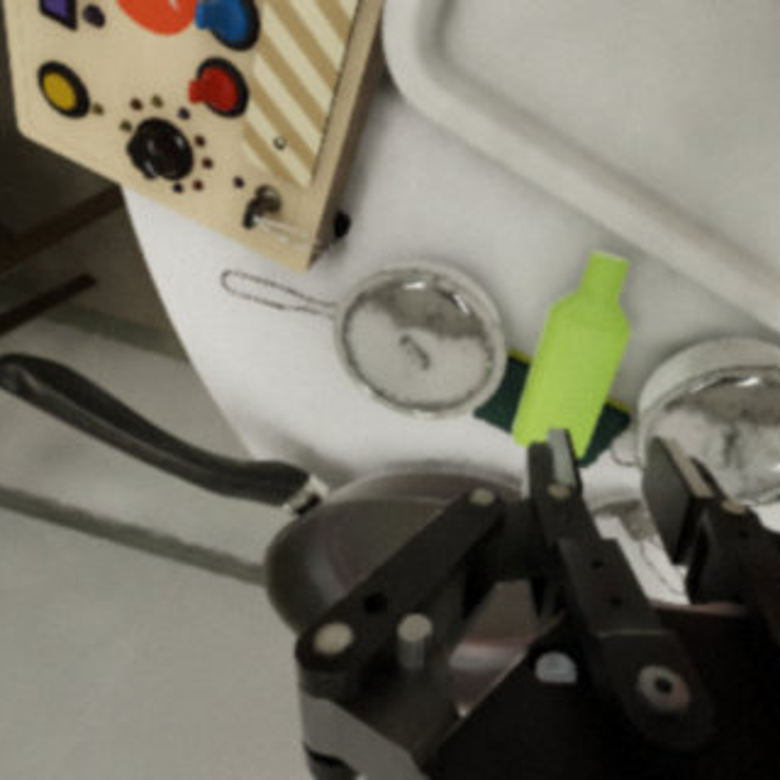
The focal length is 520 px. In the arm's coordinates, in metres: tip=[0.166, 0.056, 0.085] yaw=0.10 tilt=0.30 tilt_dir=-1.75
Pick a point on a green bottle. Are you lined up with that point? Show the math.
Green bottle: pixel (574, 383)
Where the gripper would land: (597, 302)
Error right in the image ~ -0.004 m
Error up in the image ~ -0.041 m
Image right, in the arm's axes = (cos(yaw), sin(yaw)) = (cos(0.10), sin(0.10)) = (0.995, 0.100)
Image up, in the arm's axes = (-sin(yaw), cos(yaw)) = (-0.100, 0.995)
Move = error right * image right + error up * image up = -0.004 * (0.995, 0.100) + (-0.041) * (-0.100, 0.995) = (0.000, -0.041) m
Goal = tip + move = (0.166, 0.056) + (0.000, -0.041) = (0.166, 0.015) m
Length of the move = sqrt(0.000**2 + (-0.041)**2) = 0.041 m
Lined up (within 0.02 m)? 0.041 >= 0.02, so no
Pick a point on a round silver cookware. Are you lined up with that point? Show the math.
Round silver cookware: pixel (410, 325)
Where the gripper would land: (597, 302)
Error right in the image ~ -0.094 m
Error up in the image ~ -0.025 m
Image right, in the arm's axes = (cos(yaw), sin(yaw)) = (cos(0.10), sin(0.10)) = (0.995, 0.100)
Image up, in the arm's axes = (-sin(yaw), cos(yaw)) = (-0.100, 0.995)
Move = error right * image right + error up * image up = -0.094 * (0.995, 0.100) + (-0.025) * (-0.100, 0.995) = (-0.091, -0.034) m
Goal = tip + move = (0.166, 0.056) + (-0.091, -0.034) = (0.075, 0.022) m
Length of the move = sqrt((-0.091)**2 + (-0.034)**2) = 0.097 m
Lined up (within 0.02 m)? 0.097 >= 0.02, so no
